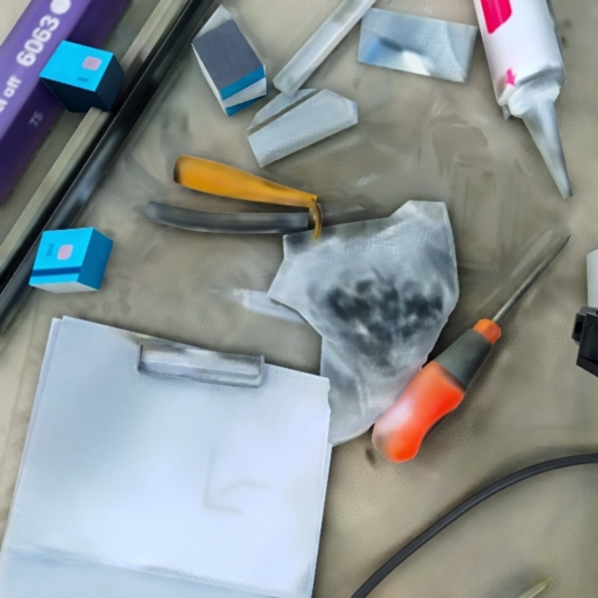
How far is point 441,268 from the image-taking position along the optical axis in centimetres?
30.3

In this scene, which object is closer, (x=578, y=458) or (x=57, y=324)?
(x=578, y=458)

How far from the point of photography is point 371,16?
0.36 metres

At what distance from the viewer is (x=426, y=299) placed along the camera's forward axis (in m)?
0.30

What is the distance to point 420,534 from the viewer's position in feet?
0.94

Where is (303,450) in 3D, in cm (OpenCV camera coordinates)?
(0.3, 10.7, 29.2)

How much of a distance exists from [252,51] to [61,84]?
0.507 feet

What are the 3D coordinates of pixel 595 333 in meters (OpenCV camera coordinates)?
(0.129, 0.015, 0.181)

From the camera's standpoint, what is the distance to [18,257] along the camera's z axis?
33.7cm

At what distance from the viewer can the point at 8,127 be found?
32.9 cm

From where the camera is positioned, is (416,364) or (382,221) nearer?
(416,364)

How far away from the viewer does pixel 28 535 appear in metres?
0.29

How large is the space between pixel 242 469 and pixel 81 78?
32.4 cm

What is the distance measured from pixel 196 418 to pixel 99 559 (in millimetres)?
114

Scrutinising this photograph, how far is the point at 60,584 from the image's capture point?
0.937 ft

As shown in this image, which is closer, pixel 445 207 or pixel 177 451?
pixel 177 451

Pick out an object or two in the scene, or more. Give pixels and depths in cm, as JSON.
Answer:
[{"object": "white sealant cartridge", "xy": [519, 43], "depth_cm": 30.6}, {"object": "shiny sheet offcut", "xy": [405, 33], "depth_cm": 36.0}, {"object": "orange black cutter", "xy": [208, 173], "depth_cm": 32.6}, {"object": "silvery plate offcut", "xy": [329, 114], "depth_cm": 35.0}]

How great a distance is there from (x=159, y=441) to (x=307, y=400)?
0.11m
